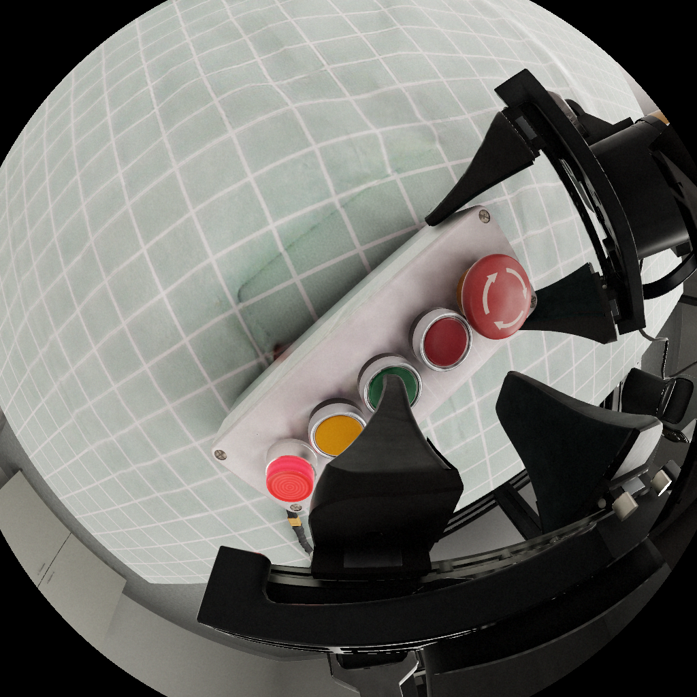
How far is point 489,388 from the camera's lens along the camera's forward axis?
0.683ft

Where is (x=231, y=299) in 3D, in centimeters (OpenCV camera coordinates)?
(-7.6, -3.2, 16.3)

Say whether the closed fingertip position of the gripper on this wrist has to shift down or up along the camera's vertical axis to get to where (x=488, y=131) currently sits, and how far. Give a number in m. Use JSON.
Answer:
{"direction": "up", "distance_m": 0.101}

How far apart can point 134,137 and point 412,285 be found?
0.236 m

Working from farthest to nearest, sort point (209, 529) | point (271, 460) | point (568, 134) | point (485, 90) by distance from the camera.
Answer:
point (209, 529) → point (485, 90) → point (271, 460) → point (568, 134)

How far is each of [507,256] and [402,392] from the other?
7.3 cm

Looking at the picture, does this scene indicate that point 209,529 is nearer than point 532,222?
No

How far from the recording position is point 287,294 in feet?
0.550

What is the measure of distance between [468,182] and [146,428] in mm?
277

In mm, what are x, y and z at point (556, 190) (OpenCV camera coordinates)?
(194, -147, 169)

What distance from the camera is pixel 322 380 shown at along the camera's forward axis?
0.119m

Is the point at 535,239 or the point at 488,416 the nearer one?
the point at 535,239

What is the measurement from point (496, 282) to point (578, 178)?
0.065 metres

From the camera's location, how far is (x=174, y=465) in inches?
7.45

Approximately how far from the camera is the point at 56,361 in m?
0.148

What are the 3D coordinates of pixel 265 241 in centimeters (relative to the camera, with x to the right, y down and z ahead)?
(-5.3, -6.8, 15.7)

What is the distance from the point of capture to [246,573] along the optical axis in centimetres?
3.7

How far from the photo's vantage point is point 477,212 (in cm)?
10.7

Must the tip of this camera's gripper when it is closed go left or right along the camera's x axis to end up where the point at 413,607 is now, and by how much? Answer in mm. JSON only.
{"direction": "left", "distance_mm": 36}

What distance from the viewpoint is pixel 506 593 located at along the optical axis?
0.020 metres

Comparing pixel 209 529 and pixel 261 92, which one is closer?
pixel 261 92

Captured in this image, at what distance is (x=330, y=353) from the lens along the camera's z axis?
11.6 cm

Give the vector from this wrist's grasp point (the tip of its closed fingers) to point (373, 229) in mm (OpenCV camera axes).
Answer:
(-29, -95, 54)

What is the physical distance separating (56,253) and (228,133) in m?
0.183

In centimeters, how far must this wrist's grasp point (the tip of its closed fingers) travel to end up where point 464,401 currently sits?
11.4

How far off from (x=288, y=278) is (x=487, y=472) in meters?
0.262

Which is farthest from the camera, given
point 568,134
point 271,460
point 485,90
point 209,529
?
point 209,529
